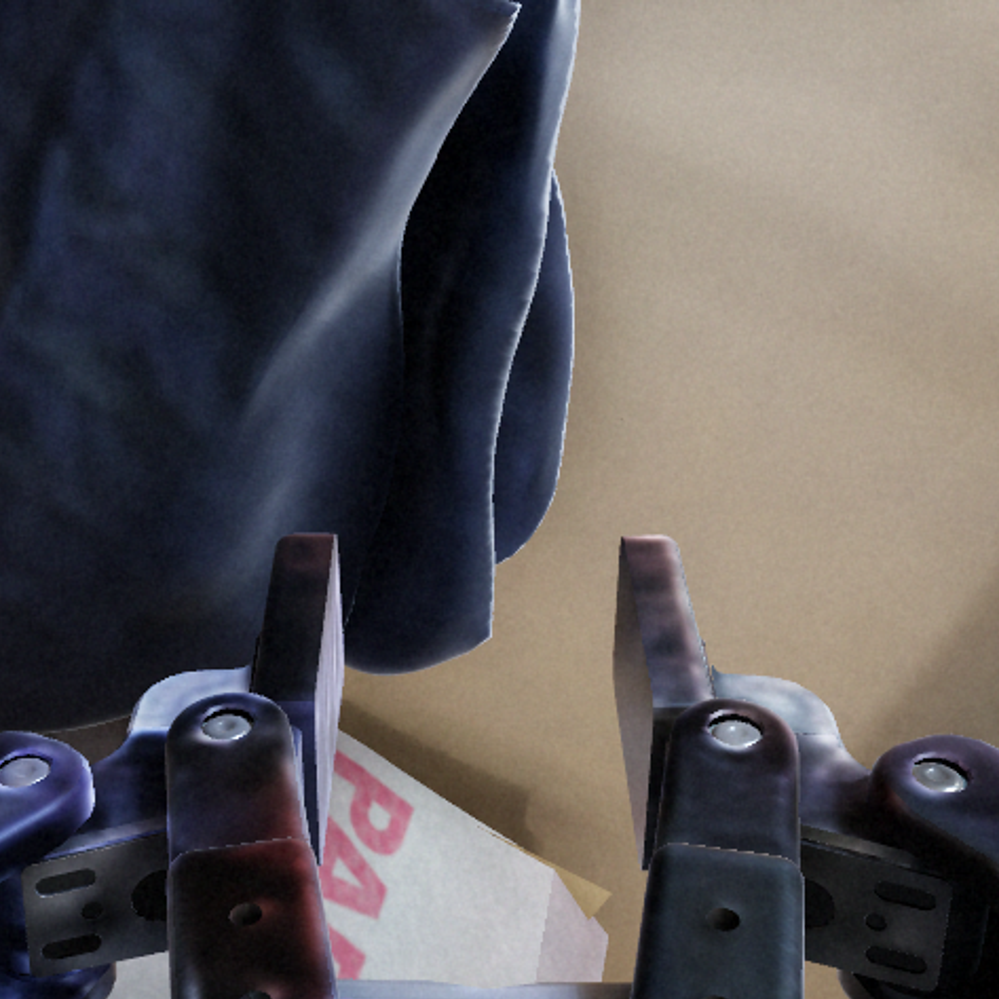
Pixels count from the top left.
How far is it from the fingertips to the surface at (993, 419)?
16.9 cm, roughly.
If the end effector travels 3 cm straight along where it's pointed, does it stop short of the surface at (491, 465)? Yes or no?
Yes.
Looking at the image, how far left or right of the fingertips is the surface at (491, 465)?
Estimate: 0.3 cm to the right.
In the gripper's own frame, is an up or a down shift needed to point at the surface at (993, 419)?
Move down.
